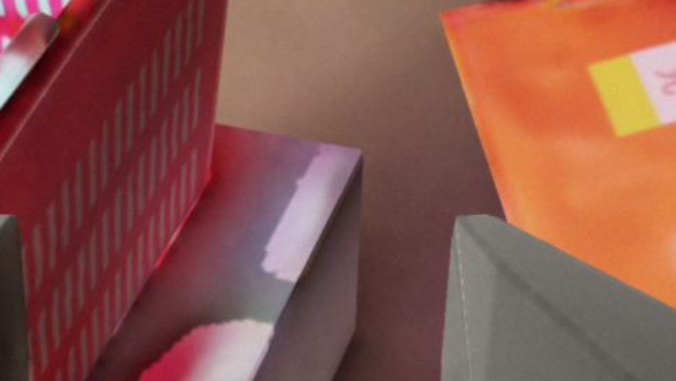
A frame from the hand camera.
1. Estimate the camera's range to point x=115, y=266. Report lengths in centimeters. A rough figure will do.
69 centimeters
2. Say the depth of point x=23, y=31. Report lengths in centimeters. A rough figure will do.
51 centimeters
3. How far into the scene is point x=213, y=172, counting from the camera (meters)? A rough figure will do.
0.79 meters
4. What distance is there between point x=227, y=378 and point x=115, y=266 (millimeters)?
68 millimeters
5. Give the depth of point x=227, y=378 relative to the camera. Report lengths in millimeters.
696 millimeters
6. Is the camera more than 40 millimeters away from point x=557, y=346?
Yes
